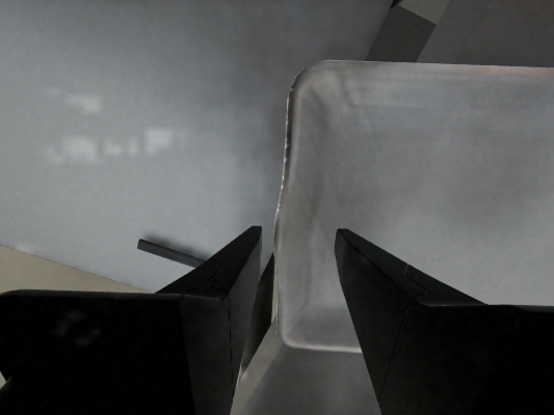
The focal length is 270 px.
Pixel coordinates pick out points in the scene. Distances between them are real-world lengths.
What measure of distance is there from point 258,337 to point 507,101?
374mm

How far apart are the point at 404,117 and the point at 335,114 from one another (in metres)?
0.026

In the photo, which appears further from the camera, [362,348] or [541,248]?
[541,248]

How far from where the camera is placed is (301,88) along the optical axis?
0.087 m

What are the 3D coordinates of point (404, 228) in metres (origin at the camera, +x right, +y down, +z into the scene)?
(0.057, 0.010, 0.120)

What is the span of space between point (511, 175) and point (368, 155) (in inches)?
2.32

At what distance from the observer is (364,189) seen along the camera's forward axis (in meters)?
0.112

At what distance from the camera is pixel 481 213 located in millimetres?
116

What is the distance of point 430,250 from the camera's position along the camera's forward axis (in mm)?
124

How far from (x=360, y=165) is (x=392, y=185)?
0.66 inches

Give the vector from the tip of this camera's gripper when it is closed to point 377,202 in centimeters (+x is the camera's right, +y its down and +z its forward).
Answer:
(3.5, -1.5, 0.4)

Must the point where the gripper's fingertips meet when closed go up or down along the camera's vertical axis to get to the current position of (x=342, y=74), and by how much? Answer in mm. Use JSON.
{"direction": "up", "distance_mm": 56}

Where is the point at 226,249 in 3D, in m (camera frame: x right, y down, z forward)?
(-0.016, 0.013, 0.081)

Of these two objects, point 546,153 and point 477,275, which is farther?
point 477,275

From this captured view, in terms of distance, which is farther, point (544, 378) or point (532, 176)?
point (532, 176)

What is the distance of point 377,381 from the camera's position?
2.90 inches

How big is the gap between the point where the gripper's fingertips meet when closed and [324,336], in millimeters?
64

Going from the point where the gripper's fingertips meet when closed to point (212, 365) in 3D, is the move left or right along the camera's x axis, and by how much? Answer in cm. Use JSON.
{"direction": "left", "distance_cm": 2.1}

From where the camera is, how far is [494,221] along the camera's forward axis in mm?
117

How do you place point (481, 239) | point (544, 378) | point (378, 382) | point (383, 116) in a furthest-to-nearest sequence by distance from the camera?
point (481, 239)
point (383, 116)
point (378, 382)
point (544, 378)

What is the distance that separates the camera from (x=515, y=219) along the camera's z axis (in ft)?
0.382

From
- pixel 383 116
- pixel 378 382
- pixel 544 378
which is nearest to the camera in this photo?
pixel 544 378

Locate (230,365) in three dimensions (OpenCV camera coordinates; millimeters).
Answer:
(-12, 39, 66)

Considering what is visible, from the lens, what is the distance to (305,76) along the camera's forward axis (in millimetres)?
85

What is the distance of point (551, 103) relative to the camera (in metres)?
0.092

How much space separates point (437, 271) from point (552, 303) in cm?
6.5

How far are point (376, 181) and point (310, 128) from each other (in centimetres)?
3.7
